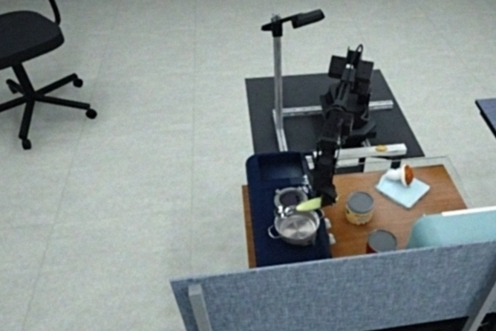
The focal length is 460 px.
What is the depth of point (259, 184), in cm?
117.7
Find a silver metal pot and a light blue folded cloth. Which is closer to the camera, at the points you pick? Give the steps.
Silver metal pot: pixel (295, 234), depth ≈ 104.9 cm
Light blue folded cloth: pixel (400, 193), depth ≈ 121.8 cm
Comparison: 104.9 < 121.8
Answer: silver metal pot
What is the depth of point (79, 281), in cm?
182.2
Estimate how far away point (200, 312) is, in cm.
84.5
